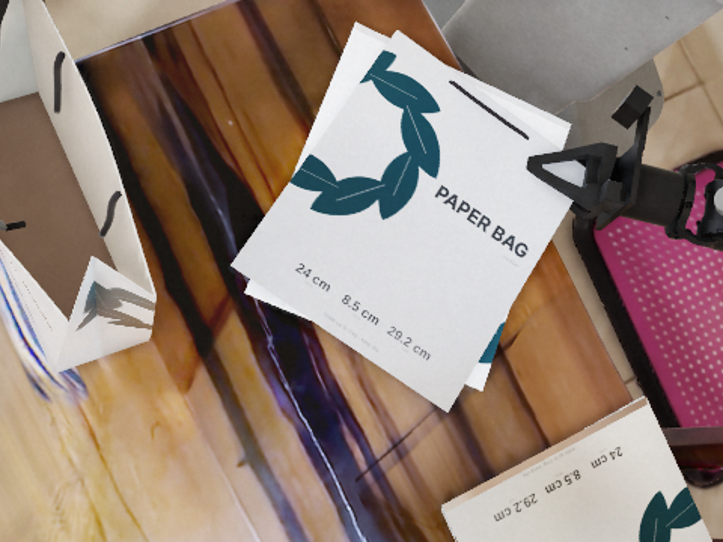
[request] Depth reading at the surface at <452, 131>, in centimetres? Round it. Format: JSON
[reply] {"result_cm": 104}
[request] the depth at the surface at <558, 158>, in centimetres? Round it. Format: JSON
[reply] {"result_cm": 105}
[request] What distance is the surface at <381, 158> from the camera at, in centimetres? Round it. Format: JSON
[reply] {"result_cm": 101}
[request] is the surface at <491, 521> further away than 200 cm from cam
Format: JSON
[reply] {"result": false}
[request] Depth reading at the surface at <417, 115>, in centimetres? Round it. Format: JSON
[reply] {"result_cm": 103}
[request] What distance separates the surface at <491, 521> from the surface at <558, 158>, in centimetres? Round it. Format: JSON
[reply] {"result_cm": 36}
